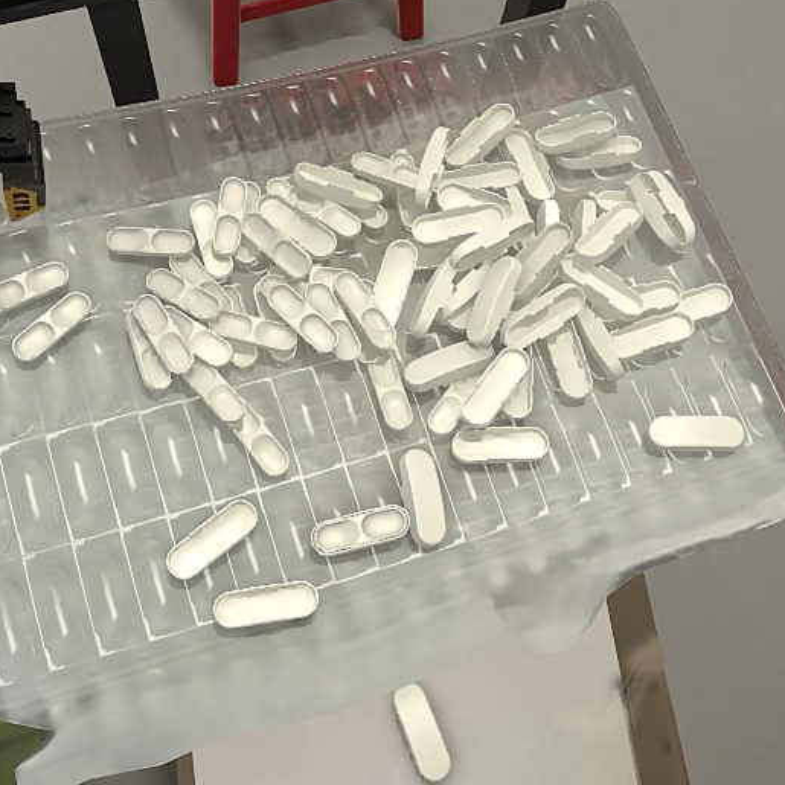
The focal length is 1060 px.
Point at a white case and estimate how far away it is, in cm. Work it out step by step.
Location: (429, 511)
Endpoints: (414, 449), (430, 547)
Size in the image = sqrt((430 - 414)^2 + (547 - 449)^2) = 99 px
True size: about 6.8 cm
Distance = focal length * true size / size in the image = 1060 * 6.8 / 99 = 72.8 cm
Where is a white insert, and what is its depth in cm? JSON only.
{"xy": [174, 288], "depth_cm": 75.9}
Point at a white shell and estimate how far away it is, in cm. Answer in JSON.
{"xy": [526, 156], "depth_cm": 83.2}
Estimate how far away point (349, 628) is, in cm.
71.7
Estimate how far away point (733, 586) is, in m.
1.315
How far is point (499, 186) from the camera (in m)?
0.801
